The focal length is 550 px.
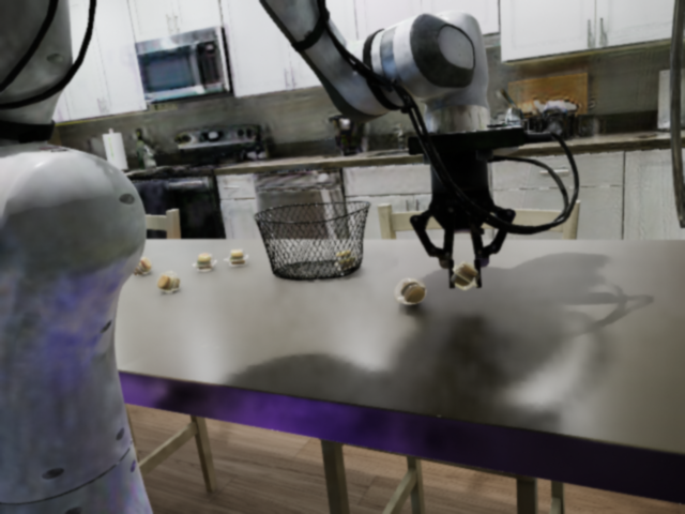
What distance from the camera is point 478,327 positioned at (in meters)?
0.65

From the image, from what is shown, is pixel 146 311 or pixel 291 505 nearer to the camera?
pixel 146 311

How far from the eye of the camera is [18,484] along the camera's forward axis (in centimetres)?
39.0

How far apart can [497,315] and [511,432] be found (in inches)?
9.88

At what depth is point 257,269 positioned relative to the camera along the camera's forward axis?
1.02m

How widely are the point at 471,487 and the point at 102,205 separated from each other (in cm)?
169.3

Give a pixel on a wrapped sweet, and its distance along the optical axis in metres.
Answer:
(461,278), 0.702 metres

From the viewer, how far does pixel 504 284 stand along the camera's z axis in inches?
31.01

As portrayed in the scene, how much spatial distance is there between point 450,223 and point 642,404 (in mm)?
326

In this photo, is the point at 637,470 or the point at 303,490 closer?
the point at 637,470

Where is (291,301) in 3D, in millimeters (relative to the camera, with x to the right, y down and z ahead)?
(-75, 65, 811)

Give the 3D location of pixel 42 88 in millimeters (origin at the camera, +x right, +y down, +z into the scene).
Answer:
(-216, -121, 396)

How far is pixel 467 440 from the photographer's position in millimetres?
459

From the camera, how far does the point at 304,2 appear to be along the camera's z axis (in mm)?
634

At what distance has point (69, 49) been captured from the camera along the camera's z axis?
1.309ft

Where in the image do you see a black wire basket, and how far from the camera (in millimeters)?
(282,274), 925 millimeters

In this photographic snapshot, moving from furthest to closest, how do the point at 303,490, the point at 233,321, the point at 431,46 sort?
1. the point at 303,490
2. the point at 233,321
3. the point at 431,46

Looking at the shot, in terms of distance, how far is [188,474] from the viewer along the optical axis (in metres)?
1.96

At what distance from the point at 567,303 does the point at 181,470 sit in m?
1.72
